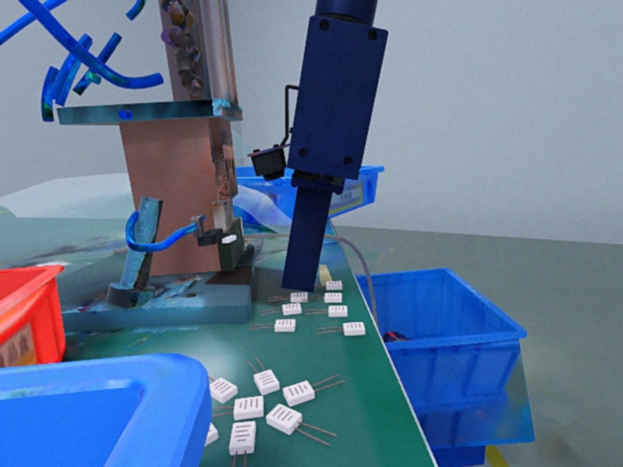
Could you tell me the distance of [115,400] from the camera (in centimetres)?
9.3

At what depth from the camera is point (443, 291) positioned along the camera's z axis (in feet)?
3.696

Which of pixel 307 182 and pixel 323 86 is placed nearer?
pixel 323 86

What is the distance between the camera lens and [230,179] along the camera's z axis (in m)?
0.344

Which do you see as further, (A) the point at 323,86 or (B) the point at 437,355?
(B) the point at 437,355

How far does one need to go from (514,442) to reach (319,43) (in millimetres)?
902

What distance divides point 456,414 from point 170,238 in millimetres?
753

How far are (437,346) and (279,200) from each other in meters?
0.472

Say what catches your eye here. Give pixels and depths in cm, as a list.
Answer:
- blue air hose (97, 68): 24.1 cm
- clear plastic bag (117, 189): 49.4 cm

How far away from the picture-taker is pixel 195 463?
0.260 ft

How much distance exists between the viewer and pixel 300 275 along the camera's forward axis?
29.0cm

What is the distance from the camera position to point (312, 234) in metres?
0.280

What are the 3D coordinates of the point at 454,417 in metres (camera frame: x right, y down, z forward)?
(0.304, 0.393, 0.759)

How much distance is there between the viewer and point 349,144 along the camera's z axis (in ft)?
0.681

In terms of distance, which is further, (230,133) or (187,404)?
(230,133)

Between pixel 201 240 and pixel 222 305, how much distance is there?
0.188 ft

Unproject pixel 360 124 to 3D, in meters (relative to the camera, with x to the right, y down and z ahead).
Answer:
(0.028, -0.063, 0.205)

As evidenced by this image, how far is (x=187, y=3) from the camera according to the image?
0.938ft
